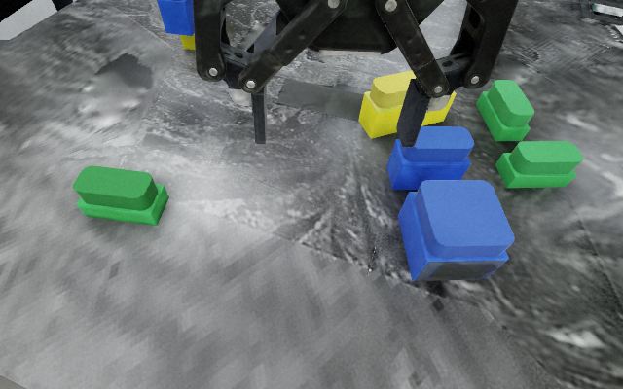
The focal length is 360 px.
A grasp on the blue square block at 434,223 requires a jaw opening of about 8.3 cm.
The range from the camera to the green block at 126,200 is 28.1 cm.
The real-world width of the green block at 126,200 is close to 4.5 cm.
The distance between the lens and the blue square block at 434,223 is 25.6 cm.
